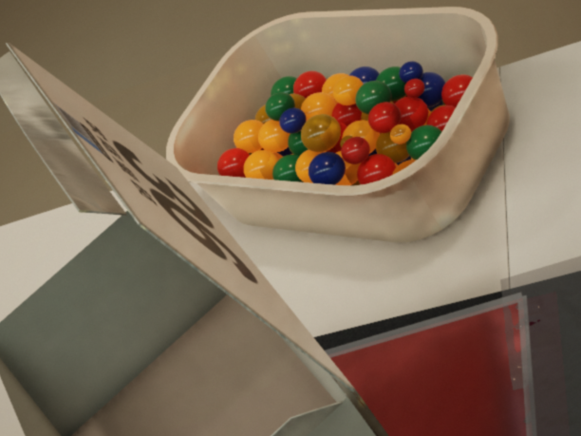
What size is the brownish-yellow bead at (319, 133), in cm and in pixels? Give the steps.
Real size: about 1.9 cm
Endpoints: (306, 147), (335, 118)
Size in the image = sqrt((335 - 306)^2 + (147 - 118)^2) = 41 px
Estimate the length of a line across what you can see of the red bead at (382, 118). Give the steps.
Real size: about 1.6 cm
Endpoints: (372, 129), (396, 105)
Size in the image = sqrt((396 - 372)^2 + (129 - 105)^2) = 34 px
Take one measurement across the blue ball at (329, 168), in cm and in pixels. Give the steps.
Real size: about 1.7 cm
Endpoints: (308, 168), (345, 168)
Size in the image = 345 - 308 = 37 px
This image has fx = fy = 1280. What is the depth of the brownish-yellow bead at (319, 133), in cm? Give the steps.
Depth = focal length * real size / size in the image = 1280 * 1.9 / 41 = 59.3 cm
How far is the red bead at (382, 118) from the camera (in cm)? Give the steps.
Depth = focal length * real size / size in the image = 1280 * 1.6 / 34 = 60.2 cm
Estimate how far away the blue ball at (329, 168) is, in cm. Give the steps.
Depth = focal length * real size / size in the image = 1280 * 1.7 / 37 = 58.8 cm
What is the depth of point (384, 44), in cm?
66.2
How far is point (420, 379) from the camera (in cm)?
53.1
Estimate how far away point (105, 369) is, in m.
0.413
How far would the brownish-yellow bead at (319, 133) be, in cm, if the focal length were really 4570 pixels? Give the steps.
Depth = focal length * real size / size in the image = 4570 * 1.9 / 41 = 211.8 cm
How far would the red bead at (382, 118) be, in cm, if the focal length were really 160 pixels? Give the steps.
Depth = focal length * real size / size in the image = 160 * 1.6 / 34 = 7.5 cm
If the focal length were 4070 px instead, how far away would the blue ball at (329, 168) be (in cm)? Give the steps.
Depth = focal length * real size / size in the image = 4070 * 1.7 / 37 = 187.0 cm
